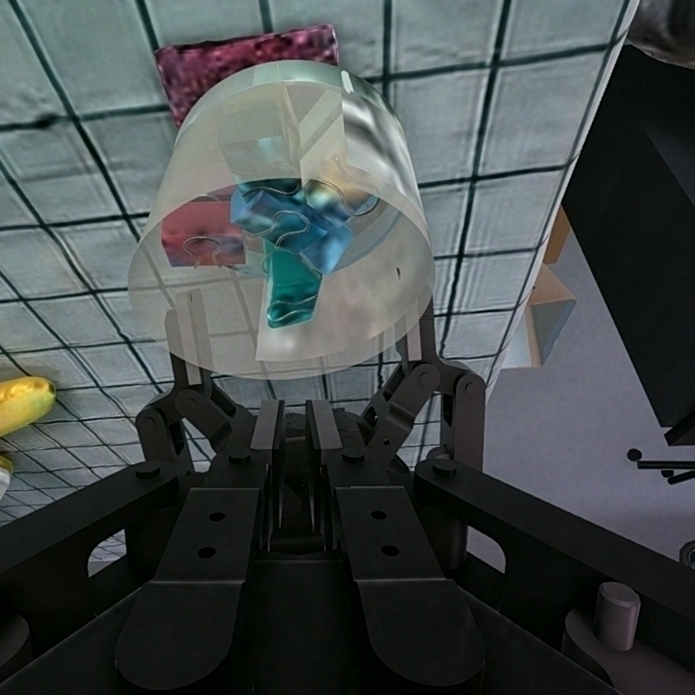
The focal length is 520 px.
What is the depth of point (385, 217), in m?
0.22
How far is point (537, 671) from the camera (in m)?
0.06
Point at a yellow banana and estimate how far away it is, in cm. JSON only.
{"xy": [14, 407], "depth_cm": 32.8}
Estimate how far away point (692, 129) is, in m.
0.44
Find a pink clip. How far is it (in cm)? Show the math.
Pixel: (206, 241)
Edges: (160, 236), (245, 233)
Span in the image = √((245 - 160)² + (236 - 233)²) = 85 px
Real span ≈ 2.9 cm
Distance from the camera = focal length · real span / span in the image = 520 · 2.9 / 85 = 17.7 cm
